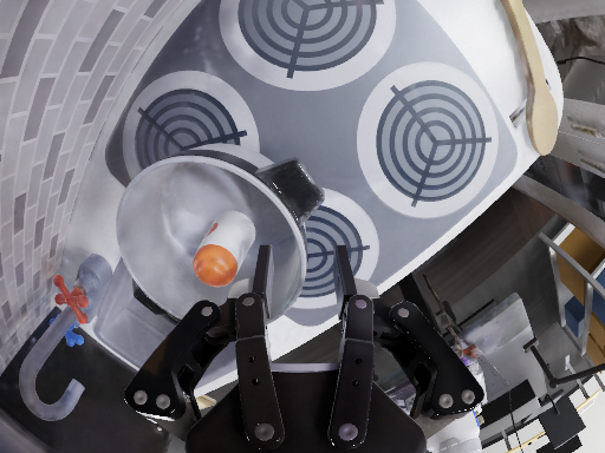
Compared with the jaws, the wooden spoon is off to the right.
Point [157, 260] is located twelve centimetres from the end effector's fingertips.
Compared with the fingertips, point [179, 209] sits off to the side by ten centimetres left.
